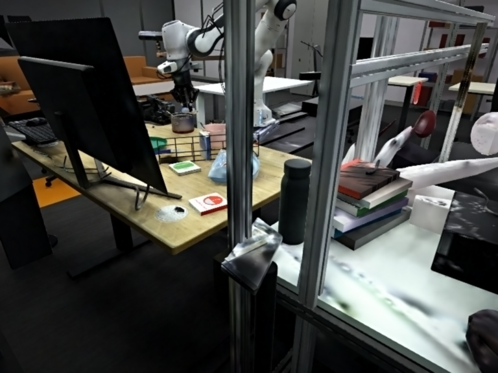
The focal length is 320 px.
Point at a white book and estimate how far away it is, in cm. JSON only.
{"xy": [216, 204], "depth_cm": 95.0}
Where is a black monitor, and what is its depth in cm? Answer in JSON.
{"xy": [102, 121], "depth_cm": 80.9}
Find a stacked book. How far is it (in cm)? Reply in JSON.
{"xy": [361, 183], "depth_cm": 85.6}
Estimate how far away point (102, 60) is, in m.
0.740
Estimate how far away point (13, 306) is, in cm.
158.3
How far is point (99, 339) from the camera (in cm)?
142.3
